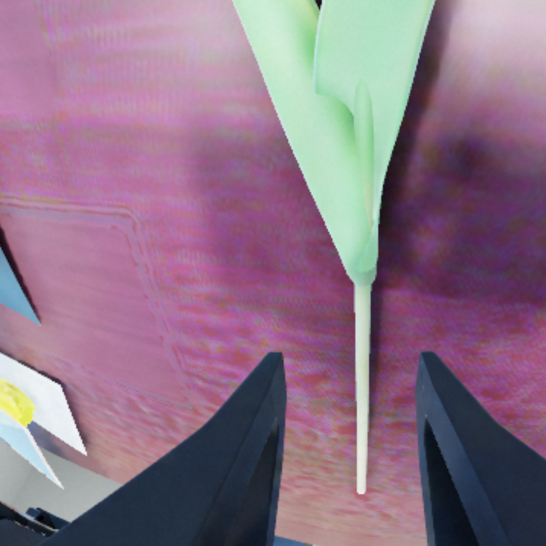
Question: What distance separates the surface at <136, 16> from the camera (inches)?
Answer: The surface at <136, 16> sits about 4.4 in away.

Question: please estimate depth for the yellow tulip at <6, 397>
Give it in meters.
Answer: Around 0.323 m.

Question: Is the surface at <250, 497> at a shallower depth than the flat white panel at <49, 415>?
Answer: yes

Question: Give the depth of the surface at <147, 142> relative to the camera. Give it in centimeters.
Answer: It's about 14.0 cm away.

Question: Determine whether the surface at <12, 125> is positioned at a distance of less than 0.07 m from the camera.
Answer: no

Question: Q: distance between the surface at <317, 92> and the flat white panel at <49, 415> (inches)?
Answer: roughly 13.6 in

